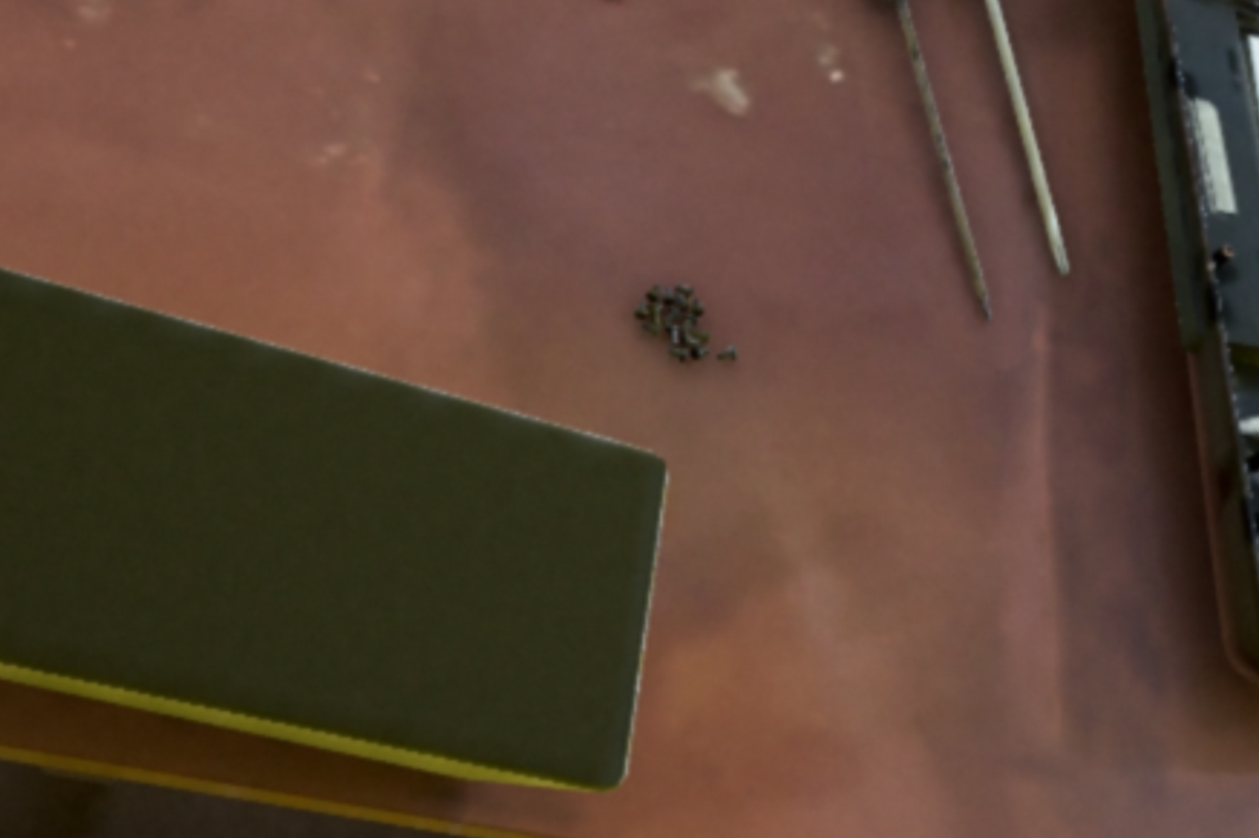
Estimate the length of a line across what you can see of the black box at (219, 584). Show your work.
True span ≈ 7.2 cm
Endpoints: (191, 719), (272, 343)
Span in pixels = √((272 − 191)² + (719 − 343)²) = 385 px
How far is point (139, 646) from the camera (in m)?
0.246
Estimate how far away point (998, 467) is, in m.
0.514
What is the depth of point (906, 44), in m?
0.574
